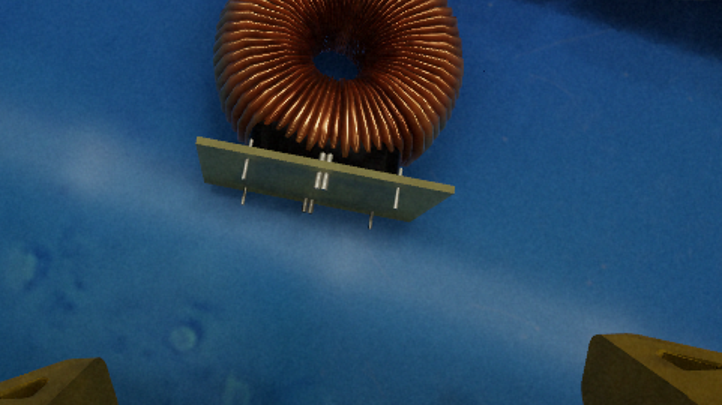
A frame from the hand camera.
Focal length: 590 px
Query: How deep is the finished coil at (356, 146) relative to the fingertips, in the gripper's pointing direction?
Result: 3.7 cm
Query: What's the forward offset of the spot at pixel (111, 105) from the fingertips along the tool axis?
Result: 6.4 cm
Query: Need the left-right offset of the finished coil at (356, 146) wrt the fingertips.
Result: 0.4 cm right
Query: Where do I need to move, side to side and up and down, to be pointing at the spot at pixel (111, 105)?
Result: 5.3 cm left; 2.0 cm up
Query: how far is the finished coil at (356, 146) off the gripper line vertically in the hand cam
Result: 2.3 cm up
